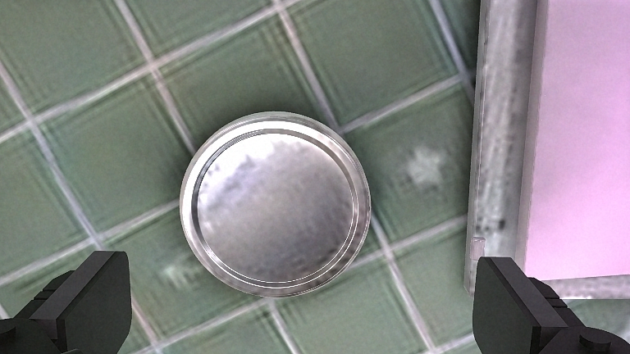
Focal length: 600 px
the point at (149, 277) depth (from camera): 23 cm
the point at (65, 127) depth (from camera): 21 cm
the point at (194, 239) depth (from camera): 21 cm
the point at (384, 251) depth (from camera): 23 cm
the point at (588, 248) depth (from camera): 20 cm
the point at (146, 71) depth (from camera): 21 cm
